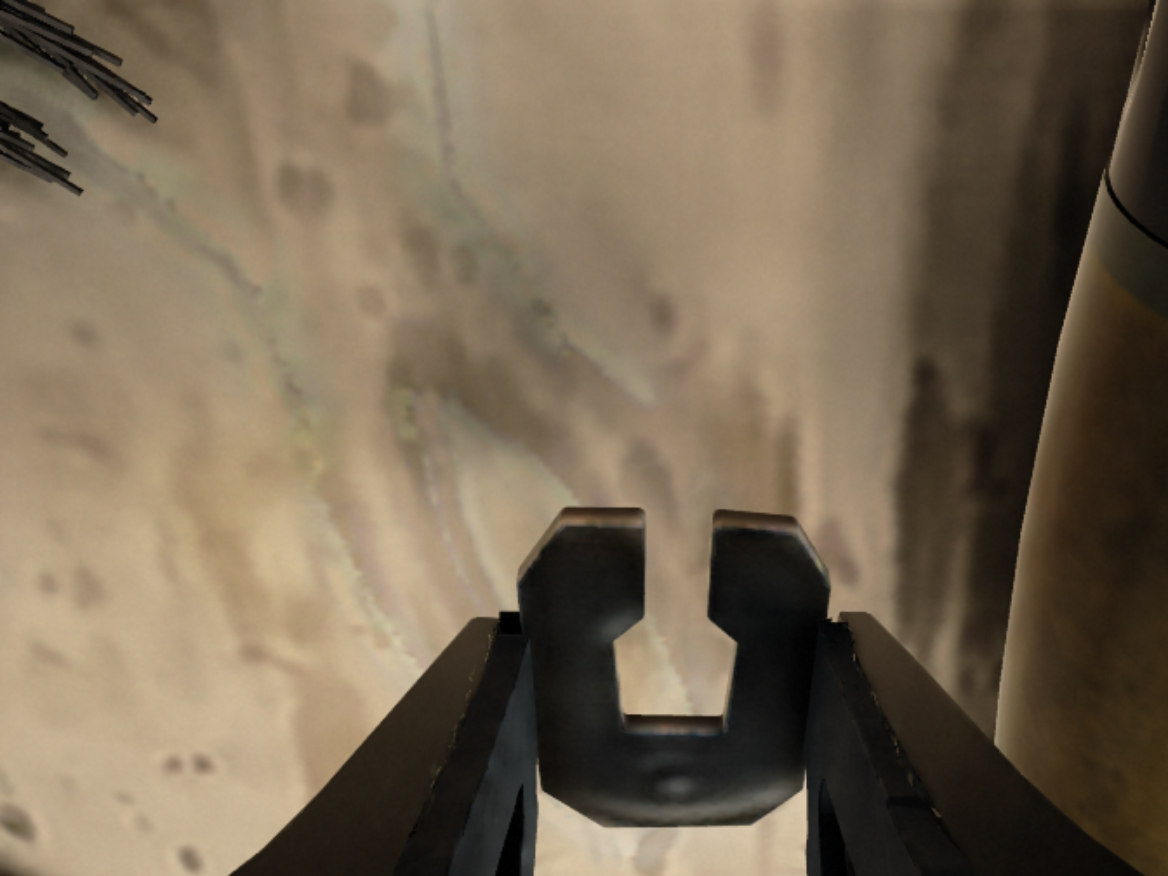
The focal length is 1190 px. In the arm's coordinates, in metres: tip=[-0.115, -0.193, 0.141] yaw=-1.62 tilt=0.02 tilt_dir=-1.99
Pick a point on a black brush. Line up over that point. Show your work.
Black brush: at (53, 37)
Going straight down, the gripper lands at: (665, 403)
Offset right in the picture ≈ -0.047 m
Offset up in the picture ≈ 0.045 m
Picture right, in the arm's axes = (cos(yaw), sin(yaw)) = (cos(-1.62), sin(-1.62)) = (-0.049, -0.999)
Picture up, in the arm's axes = (-sin(yaw), cos(yaw)) = (0.999, -0.049)
Move = offset right · picture right + offset up · picture up = -0.047 · (-0.049, -0.999) + 0.045 · (0.999, -0.049) = (0.047, 0.045) m
Goal = tip + move = (-0.115, -0.193) + (0.047, 0.045) = (-0.068, -0.148) m
Distance to move = √(0.047² + 0.045²) = 0.065 m
Lined up before the move (within 0.02 m)? 0.065 ≥ 0.02, so no
